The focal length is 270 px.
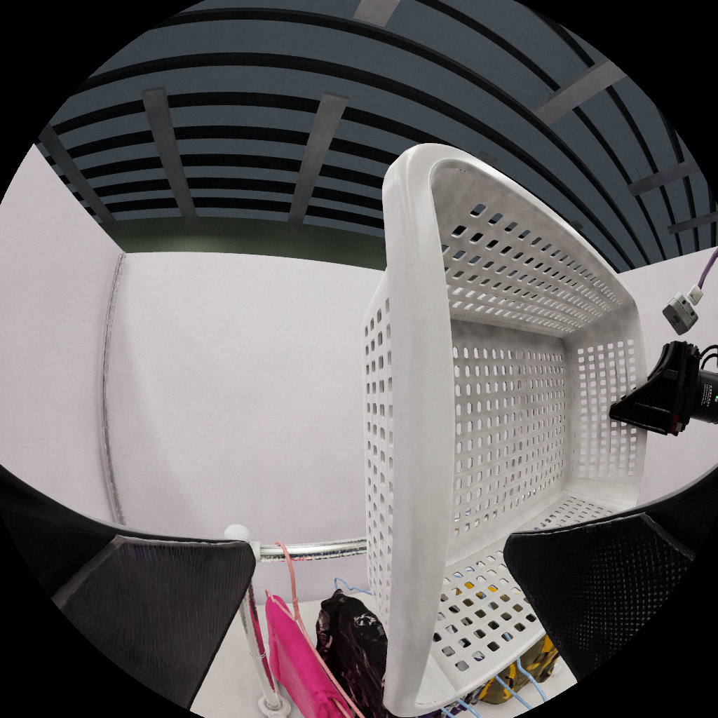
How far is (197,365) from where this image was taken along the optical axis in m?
0.506

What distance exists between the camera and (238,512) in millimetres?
505

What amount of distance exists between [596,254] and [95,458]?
2.619 ft

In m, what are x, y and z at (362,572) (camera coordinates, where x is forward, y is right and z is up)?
(0.590, 0.009, -0.599)

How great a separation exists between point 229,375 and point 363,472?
38.6 centimetres

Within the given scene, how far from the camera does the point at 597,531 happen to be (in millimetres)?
33

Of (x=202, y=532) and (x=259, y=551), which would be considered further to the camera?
(x=202, y=532)

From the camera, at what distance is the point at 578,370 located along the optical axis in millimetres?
256

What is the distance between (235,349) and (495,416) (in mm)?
511

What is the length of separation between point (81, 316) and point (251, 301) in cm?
38.3

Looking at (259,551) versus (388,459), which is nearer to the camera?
(388,459)

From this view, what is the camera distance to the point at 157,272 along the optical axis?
479 mm

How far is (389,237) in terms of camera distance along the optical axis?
2.43 inches

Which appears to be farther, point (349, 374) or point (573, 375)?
point (349, 374)

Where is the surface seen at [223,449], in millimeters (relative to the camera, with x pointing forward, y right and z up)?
(511, -294, -197)

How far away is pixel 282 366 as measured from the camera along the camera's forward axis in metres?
0.572

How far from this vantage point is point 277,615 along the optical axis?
272mm
